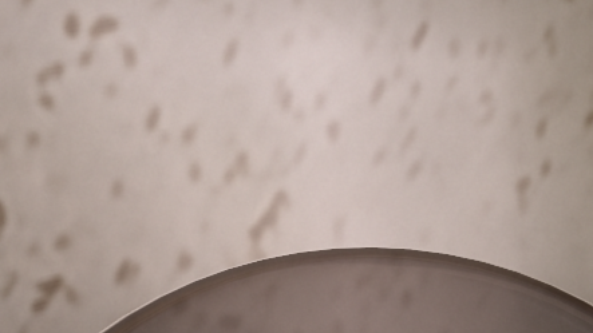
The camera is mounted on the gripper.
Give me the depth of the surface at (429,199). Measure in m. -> 0.38
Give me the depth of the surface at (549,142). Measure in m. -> 0.40
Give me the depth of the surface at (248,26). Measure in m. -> 0.35
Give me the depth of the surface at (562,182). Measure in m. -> 0.41
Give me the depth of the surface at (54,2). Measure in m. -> 0.33
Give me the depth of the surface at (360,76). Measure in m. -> 0.37
